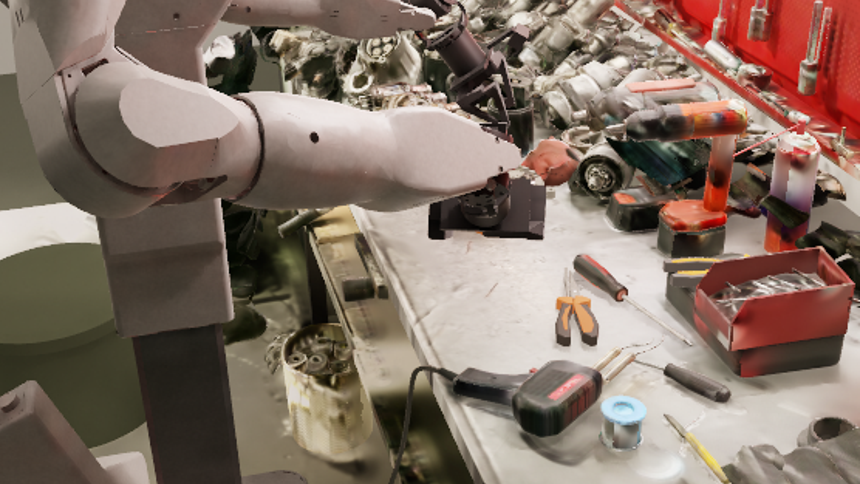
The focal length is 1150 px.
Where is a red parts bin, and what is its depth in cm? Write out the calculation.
Location: (764, 322)
Endpoints: (694, 310), (855, 286)
Size in pixels = sqrt((855 - 694)^2 + (310 - 286)^2) = 163 px
Actual size ≈ 18.4 cm
Depth = focal length * actual size / size in pixels = 1150 * 18.4 / 163 = 129.8 cm
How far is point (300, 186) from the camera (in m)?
1.01
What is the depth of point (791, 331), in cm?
136.1
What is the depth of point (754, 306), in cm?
133.4
